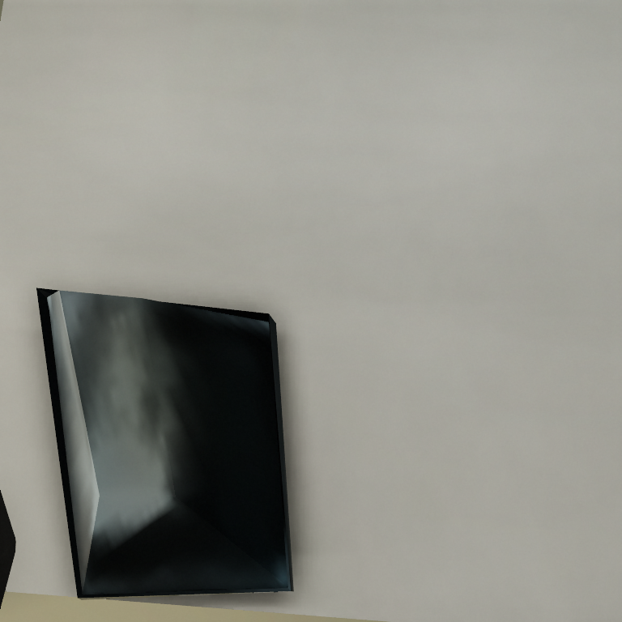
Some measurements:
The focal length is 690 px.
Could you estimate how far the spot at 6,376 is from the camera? 16.8 cm
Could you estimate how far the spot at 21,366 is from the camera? 16.9 cm
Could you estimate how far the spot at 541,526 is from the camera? 15.9 cm
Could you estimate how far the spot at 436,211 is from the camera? 17.3 cm
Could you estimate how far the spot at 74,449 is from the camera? 14.8 cm
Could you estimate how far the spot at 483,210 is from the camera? 17.3 cm
